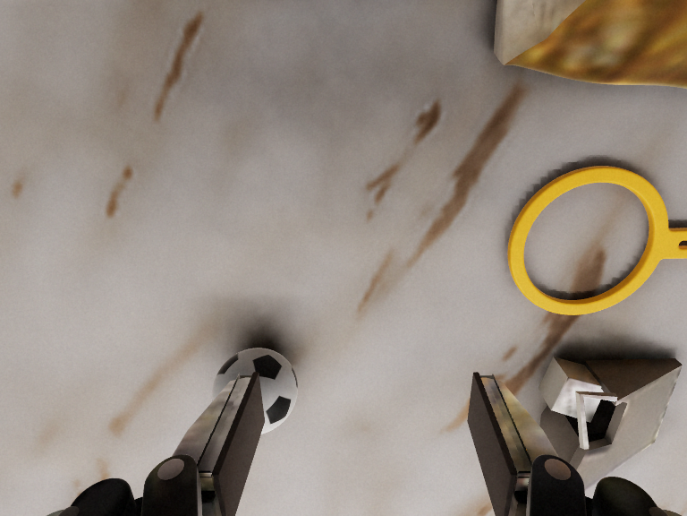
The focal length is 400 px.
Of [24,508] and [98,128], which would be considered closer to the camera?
[98,128]

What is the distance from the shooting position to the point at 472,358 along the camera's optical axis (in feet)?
0.588

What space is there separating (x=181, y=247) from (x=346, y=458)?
0.432 ft

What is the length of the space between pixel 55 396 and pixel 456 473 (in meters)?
0.200

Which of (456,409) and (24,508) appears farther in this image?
(24,508)

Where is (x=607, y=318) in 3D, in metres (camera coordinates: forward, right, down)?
(0.168, 0.115, 0.026)

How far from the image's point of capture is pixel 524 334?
6.81 inches

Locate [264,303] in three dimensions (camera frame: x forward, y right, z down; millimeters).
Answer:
(173, -33, 19)

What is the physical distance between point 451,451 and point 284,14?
204mm

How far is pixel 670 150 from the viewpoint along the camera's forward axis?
0.461 feet

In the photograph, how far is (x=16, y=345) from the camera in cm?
18.7

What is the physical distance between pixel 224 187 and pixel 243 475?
0.098m

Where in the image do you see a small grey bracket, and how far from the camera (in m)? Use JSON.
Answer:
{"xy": [602, 452], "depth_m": 0.163}

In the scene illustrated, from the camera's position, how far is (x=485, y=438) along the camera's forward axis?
4.16 inches

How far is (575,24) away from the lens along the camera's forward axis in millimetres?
105

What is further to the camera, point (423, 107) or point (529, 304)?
point (529, 304)

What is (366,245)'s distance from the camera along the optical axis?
16.1 centimetres

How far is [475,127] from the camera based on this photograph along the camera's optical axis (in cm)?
14.2
